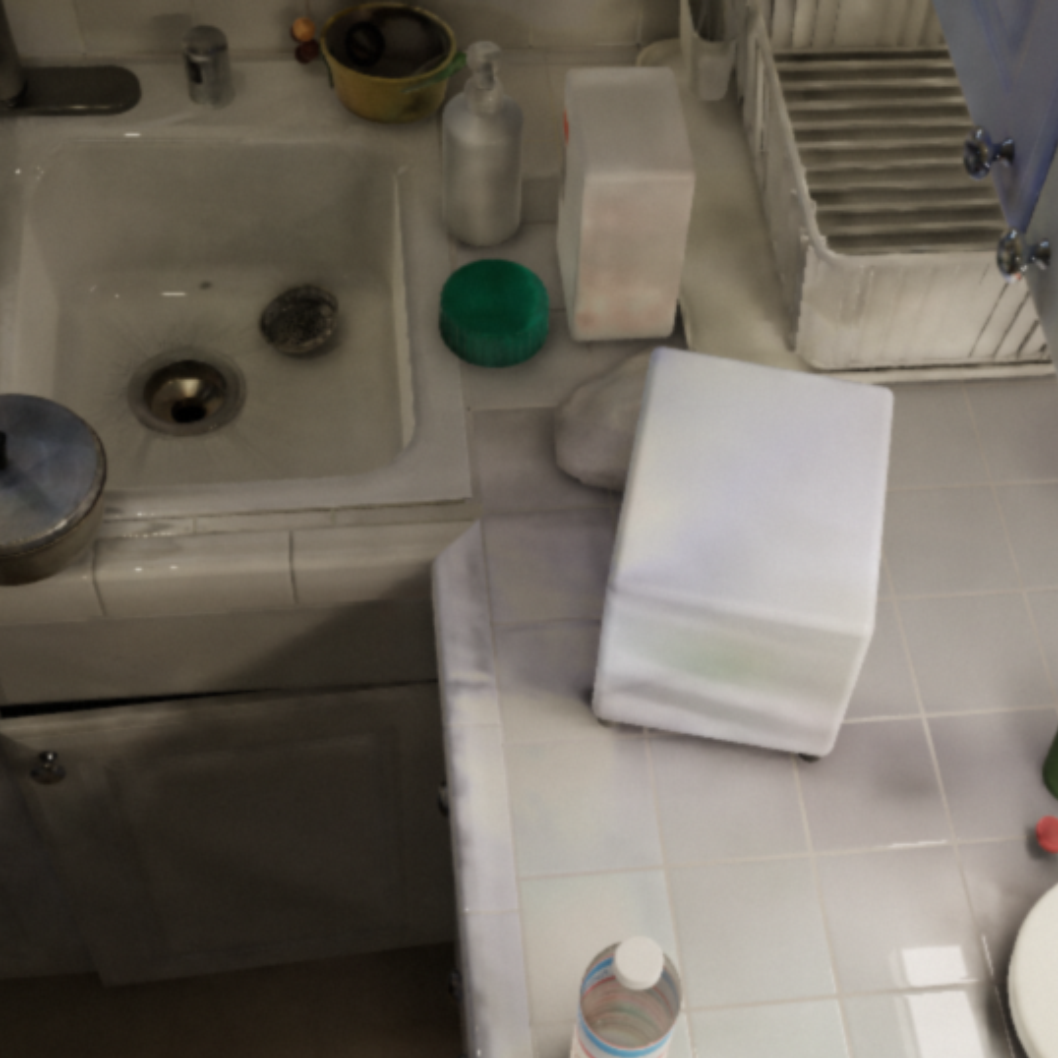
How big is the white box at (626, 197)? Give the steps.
Physical size ≈ 23.6 cm
Edges: (619, 338), (633, 67)
Size in pixels = √((633 - 619)² + (338 - 67)²) = 271 px
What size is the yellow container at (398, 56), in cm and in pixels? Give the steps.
Physical size ≈ 13.1 cm
Edges: (341, 12), (437, 107)
Size in pixels = √((437 - 341)² + (107 - 12)²) = 135 px
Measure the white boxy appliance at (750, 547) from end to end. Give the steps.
Physical size ≈ 28.4 cm
Edges: (717, 739), (781, 368)
Size in pixels = √((781 - 717)² + (739 - 368)²) = 376 px
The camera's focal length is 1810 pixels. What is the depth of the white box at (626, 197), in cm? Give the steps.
Depth = focal length · physical size / size in pixels = 1810 · 23.6 / 271 = 157.6 cm
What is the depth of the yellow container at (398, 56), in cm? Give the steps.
Depth = focal length · physical size / size in pixels = 1810 · 13.1 / 135 = 175.6 cm
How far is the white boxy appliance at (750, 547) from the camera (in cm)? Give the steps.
Depth = focal length · physical size / size in pixels = 1810 · 28.4 / 376 = 136.7 cm
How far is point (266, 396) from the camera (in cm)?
183.1
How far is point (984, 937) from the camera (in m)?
1.34
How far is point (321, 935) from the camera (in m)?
2.10
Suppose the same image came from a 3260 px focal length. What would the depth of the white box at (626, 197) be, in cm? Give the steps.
Depth = focal length · physical size / size in pixels = 3260 · 23.6 / 271 = 283.9 cm
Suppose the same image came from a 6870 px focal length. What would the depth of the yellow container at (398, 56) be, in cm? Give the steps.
Depth = focal length · physical size / size in pixels = 6870 · 13.1 / 135 = 666.6 cm
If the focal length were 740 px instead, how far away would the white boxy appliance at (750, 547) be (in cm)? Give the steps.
Depth = focal length · physical size / size in pixels = 740 · 28.4 / 376 = 55.9 cm
